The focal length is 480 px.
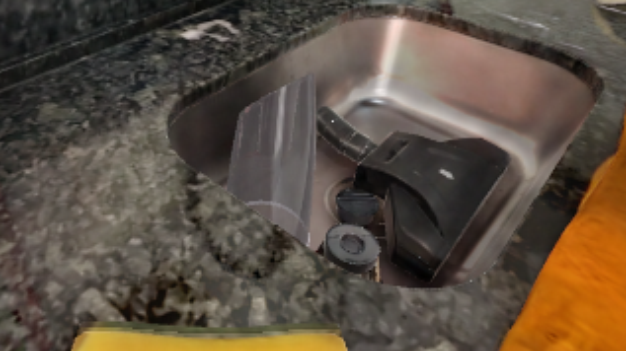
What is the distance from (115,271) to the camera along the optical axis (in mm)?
317

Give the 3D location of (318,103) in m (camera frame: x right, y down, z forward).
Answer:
(0.004, -0.110, 0.729)

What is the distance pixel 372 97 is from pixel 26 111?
53.8 centimetres

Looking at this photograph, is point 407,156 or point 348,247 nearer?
point 348,247

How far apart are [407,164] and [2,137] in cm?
45.6

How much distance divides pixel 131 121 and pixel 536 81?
0.530 meters

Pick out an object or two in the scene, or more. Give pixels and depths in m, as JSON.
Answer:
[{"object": "black vacuum floor nozzle", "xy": [441, 200], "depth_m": 0.597}]

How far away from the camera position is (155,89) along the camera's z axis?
48.3 centimetres

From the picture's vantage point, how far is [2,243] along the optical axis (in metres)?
0.315

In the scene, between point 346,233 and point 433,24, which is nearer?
point 346,233

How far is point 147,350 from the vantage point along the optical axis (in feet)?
0.483

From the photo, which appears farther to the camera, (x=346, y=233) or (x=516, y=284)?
(x=346, y=233)

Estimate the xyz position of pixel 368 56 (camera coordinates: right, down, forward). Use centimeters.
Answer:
(8.0, -19.0, 77.0)

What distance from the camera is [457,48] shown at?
731mm

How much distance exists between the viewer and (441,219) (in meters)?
0.582

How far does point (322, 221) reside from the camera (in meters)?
0.611

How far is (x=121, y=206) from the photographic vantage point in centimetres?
35.9

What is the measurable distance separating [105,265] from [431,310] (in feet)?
0.700
